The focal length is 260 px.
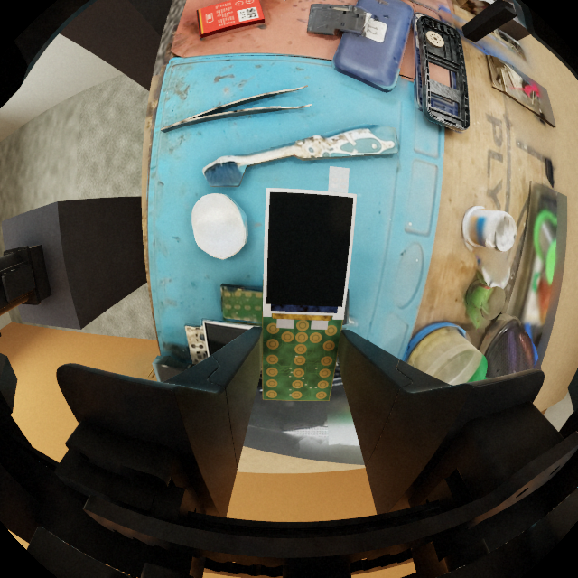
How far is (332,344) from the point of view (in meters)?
0.106

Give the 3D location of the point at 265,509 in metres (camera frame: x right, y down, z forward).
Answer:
(-0.054, 0.498, 0.422)

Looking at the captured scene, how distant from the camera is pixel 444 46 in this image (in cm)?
11.3

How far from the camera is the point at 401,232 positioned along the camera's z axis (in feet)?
0.597

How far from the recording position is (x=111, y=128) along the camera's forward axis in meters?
0.786

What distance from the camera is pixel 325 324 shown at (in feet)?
0.338

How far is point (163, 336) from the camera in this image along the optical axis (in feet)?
0.687

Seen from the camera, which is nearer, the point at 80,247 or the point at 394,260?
the point at 394,260

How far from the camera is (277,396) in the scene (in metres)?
0.116

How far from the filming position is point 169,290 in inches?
7.68

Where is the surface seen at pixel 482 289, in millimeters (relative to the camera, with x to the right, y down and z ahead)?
(177, 0, 187)

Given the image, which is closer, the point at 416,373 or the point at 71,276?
the point at 416,373

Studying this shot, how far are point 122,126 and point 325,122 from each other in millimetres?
1149

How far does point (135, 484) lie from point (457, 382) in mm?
239

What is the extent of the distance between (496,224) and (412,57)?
6.03 inches

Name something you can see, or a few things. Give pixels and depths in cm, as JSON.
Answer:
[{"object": "black screen", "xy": [325, 245], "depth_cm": 9.0}, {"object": "black phone casing", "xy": [451, 56], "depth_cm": 11.8}, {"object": "white cap", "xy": [218, 228], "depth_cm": 16.7}, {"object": "red battery", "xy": [237, 10], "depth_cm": 11.2}, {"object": "green circuit board", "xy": [312, 365], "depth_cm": 11.0}]

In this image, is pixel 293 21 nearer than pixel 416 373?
No

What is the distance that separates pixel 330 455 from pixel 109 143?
1.318 meters
